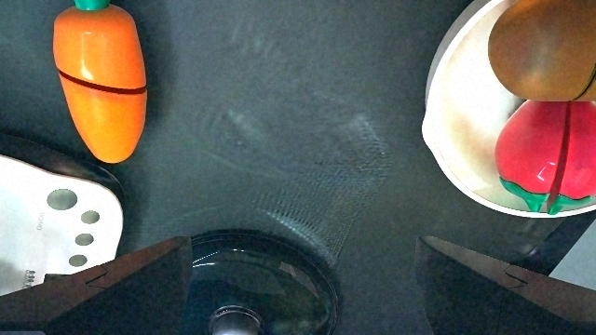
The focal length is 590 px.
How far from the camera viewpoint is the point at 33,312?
90 mm

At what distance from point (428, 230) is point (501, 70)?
0.371 feet

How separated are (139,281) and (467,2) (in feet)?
0.640

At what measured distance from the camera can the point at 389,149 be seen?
0.292 metres

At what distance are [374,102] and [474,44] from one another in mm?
51

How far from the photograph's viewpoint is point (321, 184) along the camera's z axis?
0.303 m

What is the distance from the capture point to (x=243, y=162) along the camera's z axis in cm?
29.6

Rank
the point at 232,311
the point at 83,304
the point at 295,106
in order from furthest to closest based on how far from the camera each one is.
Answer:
the point at 232,311, the point at 295,106, the point at 83,304

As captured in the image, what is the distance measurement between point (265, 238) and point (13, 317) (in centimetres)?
23.1

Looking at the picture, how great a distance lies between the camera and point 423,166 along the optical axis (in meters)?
0.297

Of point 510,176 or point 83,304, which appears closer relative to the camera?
point 83,304

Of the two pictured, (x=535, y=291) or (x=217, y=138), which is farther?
(x=217, y=138)

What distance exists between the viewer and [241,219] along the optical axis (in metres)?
0.315

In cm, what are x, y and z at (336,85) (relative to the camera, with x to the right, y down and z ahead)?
(1.8, -3.8, 27.3)

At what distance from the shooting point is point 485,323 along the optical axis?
112mm

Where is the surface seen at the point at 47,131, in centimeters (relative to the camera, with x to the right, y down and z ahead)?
(-12.2, -1.7, 28.6)

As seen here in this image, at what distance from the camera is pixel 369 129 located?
28.6 cm

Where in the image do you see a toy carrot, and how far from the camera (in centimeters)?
(100,33), 22.7 centimeters
